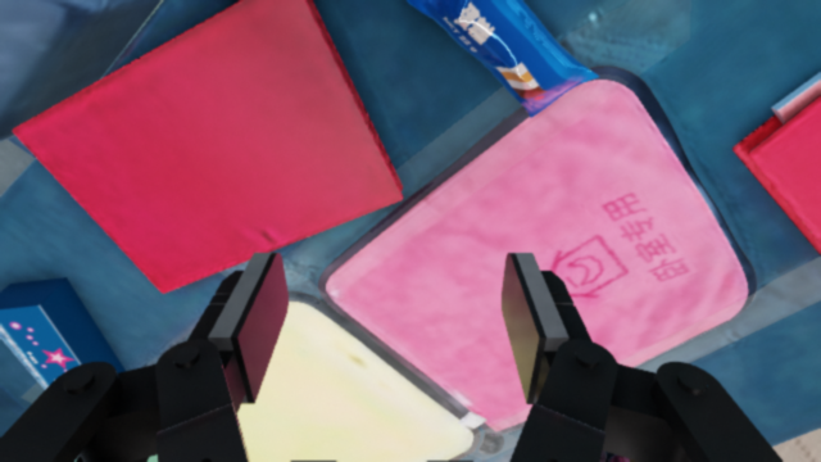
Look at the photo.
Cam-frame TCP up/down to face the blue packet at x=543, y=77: up
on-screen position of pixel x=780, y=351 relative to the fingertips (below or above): below
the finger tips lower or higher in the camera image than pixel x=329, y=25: lower
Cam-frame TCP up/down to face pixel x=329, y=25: up
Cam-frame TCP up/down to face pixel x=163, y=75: up
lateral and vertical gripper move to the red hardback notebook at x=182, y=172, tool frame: 15cm to the left, 5cm down
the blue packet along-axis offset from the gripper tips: 16cm
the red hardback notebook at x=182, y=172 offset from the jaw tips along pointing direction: 19cm
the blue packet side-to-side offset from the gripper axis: 8cm to the right
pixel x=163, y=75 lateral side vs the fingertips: left
